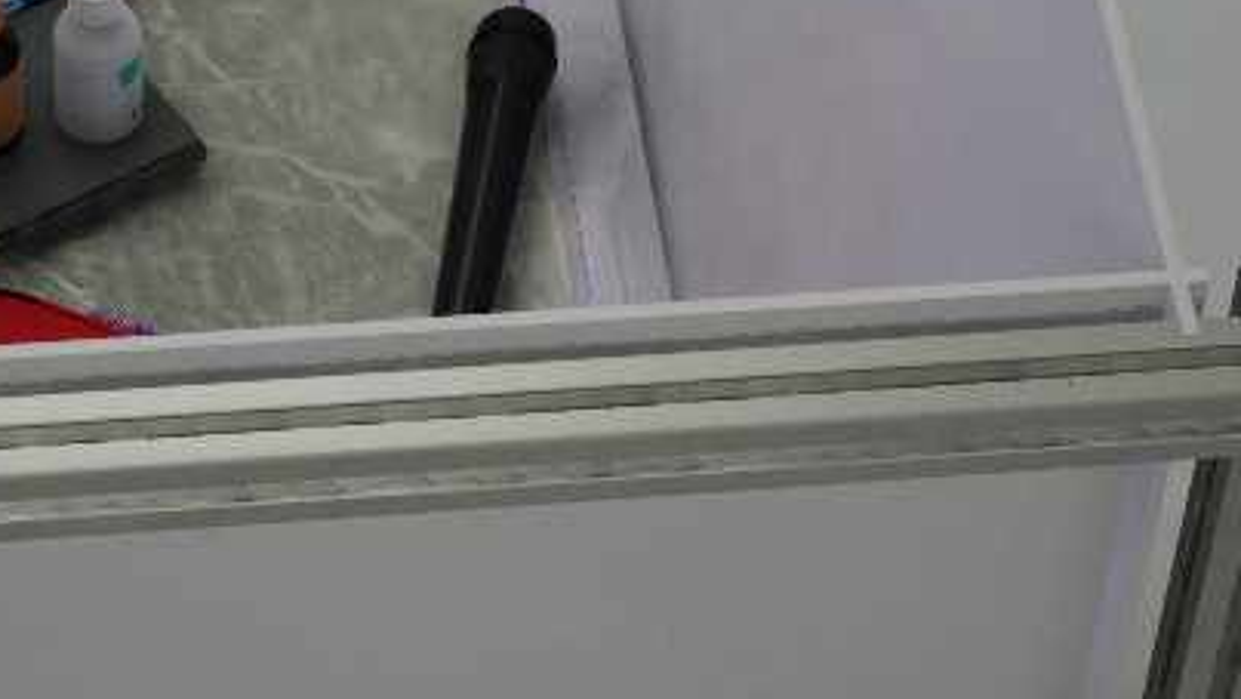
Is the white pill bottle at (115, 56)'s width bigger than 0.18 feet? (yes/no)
No.

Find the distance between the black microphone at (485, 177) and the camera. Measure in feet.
Approximately 8.6 feet.

